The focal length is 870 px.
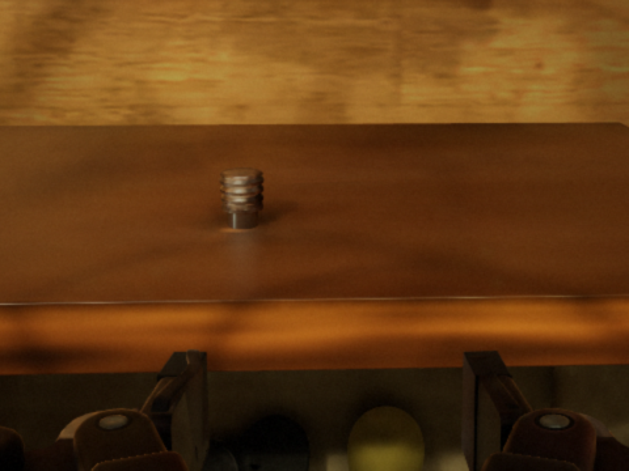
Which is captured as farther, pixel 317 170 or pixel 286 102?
pixel 286 102

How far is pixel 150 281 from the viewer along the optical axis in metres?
0.216

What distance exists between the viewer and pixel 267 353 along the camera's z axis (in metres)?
0.209

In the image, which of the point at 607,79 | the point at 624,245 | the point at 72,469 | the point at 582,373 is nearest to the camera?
the point at 72,469

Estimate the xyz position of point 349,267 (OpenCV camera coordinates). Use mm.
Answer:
(9, 8, 225)

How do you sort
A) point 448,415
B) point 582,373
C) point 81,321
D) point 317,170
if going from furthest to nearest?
1. point 448,415
2. point 582,373
3. point 317,170
4. point 81,321

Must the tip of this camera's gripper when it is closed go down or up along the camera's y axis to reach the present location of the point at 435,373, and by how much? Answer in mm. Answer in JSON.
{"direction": "down", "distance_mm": 35}

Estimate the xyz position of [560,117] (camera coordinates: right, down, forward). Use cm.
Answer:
(32.9, -15.9, 115.7)

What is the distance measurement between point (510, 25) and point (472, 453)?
102.9 cm

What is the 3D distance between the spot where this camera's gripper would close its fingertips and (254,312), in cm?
3.3

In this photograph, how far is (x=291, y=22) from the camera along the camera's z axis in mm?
1113

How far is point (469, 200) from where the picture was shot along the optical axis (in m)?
0.286

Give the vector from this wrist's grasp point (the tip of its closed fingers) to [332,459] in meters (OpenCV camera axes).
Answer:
(0.005, 0.081, 0.256)

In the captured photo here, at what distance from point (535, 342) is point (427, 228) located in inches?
2.31

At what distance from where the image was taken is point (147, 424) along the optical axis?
5.17 inches

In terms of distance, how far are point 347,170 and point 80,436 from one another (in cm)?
21.1

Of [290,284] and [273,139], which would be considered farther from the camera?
[273,139]

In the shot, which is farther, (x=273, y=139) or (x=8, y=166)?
(x=273, y=139)

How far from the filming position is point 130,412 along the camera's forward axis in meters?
0.136

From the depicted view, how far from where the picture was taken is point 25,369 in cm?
20.9

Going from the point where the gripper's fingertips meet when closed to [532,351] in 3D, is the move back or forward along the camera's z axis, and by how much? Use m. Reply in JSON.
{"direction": "forward", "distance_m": 0.029}

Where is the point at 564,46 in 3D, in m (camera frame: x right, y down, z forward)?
(0.326, -0.247, 1.128)

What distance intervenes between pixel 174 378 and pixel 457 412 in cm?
29.9

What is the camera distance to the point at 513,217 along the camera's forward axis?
26.7 cm

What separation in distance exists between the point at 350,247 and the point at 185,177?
0.100m

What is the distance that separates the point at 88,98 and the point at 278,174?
0.877m

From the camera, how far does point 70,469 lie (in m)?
0.130
